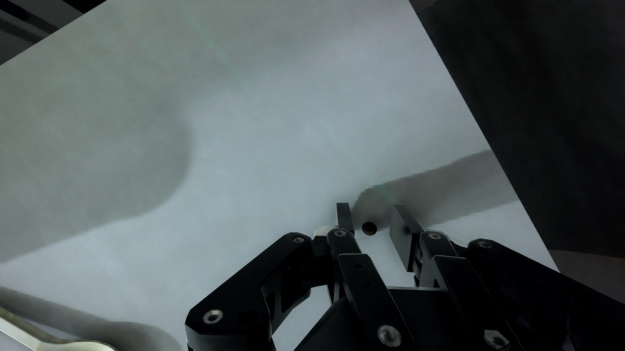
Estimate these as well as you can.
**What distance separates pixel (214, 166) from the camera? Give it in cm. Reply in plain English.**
About 17.5 centimetres from the camera.

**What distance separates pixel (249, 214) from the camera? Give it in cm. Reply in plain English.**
About 17.5 centimetres from the camera.

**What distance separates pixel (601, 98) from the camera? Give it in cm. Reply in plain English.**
About 30.6 centimetres from the camera.

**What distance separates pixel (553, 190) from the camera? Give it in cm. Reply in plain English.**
About 39.6 centimetres from the camera.

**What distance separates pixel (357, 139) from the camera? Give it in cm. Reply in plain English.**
About 17.2 centimetres from the camera.

